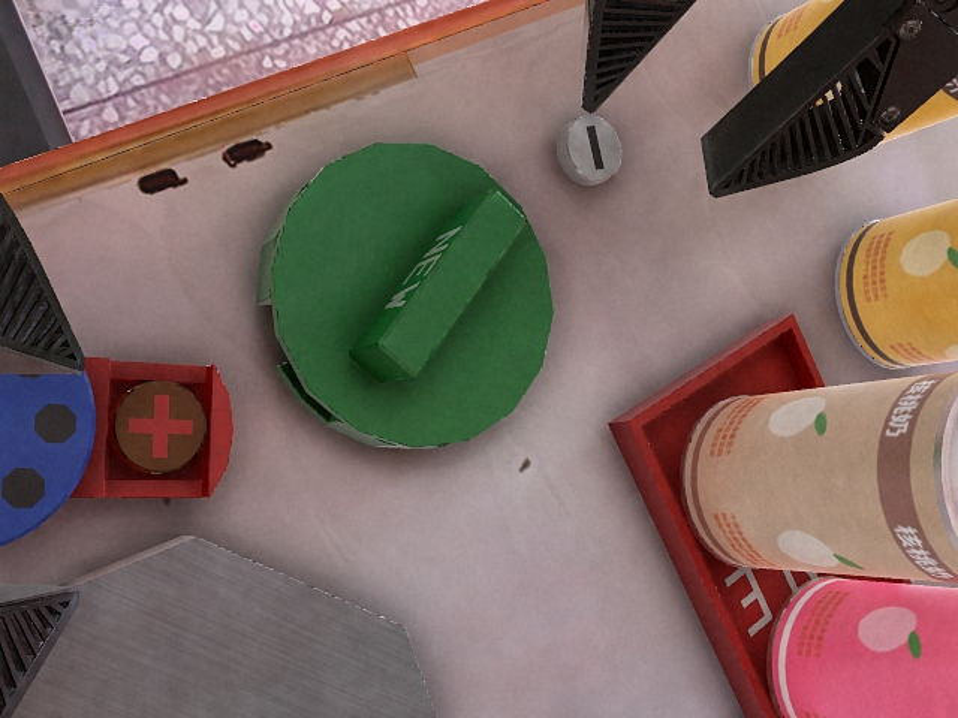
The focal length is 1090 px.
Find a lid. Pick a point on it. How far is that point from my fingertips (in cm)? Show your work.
Where the fingertips would meet: pixel (10, 477), depth ≈ 19.0 cm
Lid: pixel (463, 292), depth ≈ 30.1 cm
Ahead = object depth - fingertip depth = 30.1 - 19.0 = 11.1 cm
Right of the fingertips ≈ 7.8 cm
Down from the fingertips ≈ -3.9 cm
Straight-line distance = √(ahead² + right² + down²) = √(11.1² + 7.8² + (-3.9)²) = 14.1 cm
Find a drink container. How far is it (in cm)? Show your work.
Position in the image: (812, 465)
Edges: (818, 387), (818, 572)
Apparent size = 572 - 387 = 185 px
True size ≈ 5.8 cm
Distance from the camera = focal length · true size / apparent size = 1090 · 5.8 / 185 = 34.2 cm
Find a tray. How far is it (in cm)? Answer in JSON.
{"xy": [731, 626], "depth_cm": 36.5}
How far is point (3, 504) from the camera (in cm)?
24.4
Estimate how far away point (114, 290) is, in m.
0.293
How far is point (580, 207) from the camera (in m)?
0.371
